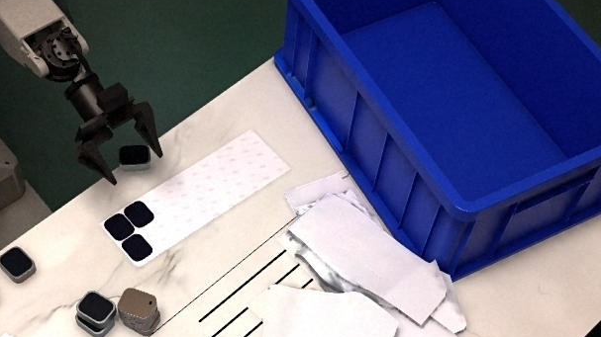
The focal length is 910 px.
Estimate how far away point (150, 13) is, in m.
2.875
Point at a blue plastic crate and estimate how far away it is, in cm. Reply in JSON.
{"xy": [525, 124], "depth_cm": 173.4}
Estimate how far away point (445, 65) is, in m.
1.800
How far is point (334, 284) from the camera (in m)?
1.541
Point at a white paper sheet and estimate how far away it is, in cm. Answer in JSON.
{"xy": [362, 331], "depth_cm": 148.1}
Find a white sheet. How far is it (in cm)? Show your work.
Location: (336, 220)
Edges: (304, 212), (440, 302)
Size in the image = sqrt((440 - 304)^2 + (302 - 212)^2) = 163 px
Actual size: about 28.3 cm
Distance from the camera = focal length * actual size / size in the image = 910 * 28.3 / 163 = 158.0 cm
